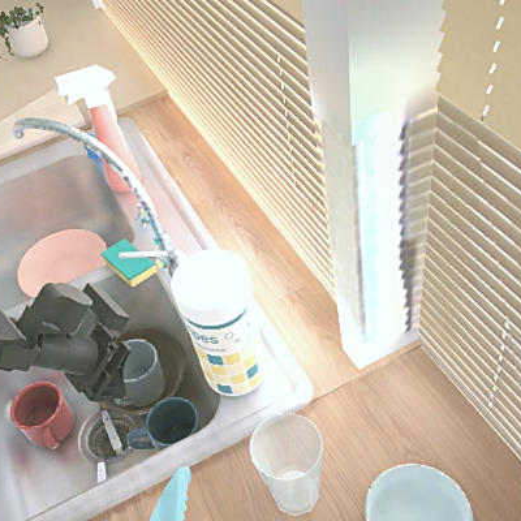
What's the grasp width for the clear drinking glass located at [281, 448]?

8.0 cm

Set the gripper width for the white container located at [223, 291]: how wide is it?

9.0 cm

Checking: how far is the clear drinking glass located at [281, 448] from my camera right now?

81.1 cm

